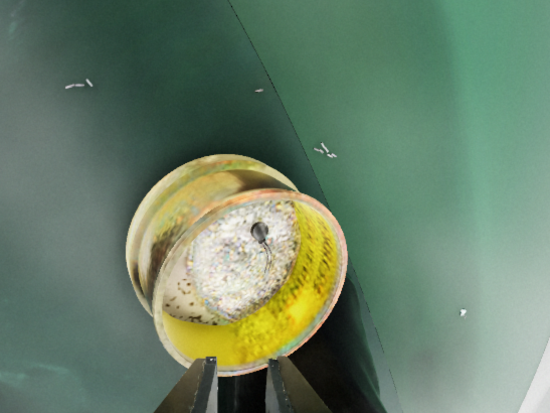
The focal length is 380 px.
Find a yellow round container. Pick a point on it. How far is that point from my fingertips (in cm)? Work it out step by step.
Where the fingertips would meet: at (242, 376), depth ≈ 9.4 cm
Yellow round container: at (235, 342), depth ≈ 17.1 cm
Ahead = object depth - fingertip depth = 17.1 - 9.4 = 7.7 cm
Right of the fingertips ≈ -0.3 cm
Down from the fingertips ≈ 0.8 cm
Total distance = √(ahead² + right² + down²) = √(7.7² + (-0.3)² + 0.8²) = 7.7 cm
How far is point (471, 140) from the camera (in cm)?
22.1
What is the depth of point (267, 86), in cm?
14.8
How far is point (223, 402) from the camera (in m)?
0.188
